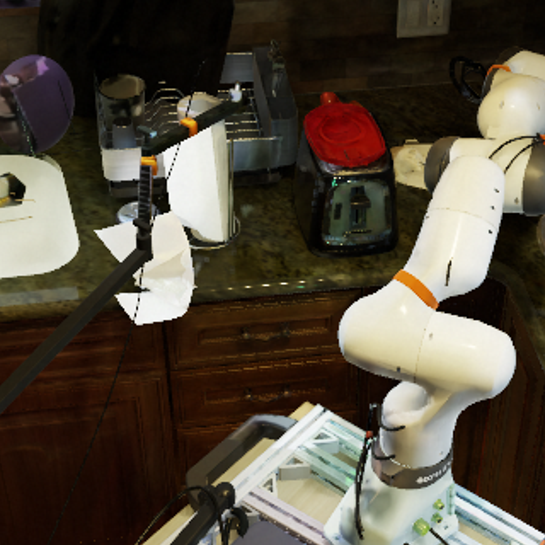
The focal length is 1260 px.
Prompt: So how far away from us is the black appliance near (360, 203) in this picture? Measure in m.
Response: 2.27 metres.

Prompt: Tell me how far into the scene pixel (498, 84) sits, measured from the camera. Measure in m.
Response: 2.00 metres.

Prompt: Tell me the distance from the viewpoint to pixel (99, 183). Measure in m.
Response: 2.55 metres.

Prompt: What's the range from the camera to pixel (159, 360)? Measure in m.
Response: 2.42 metres.

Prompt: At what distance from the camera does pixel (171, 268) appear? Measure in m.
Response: 2.25 metres.

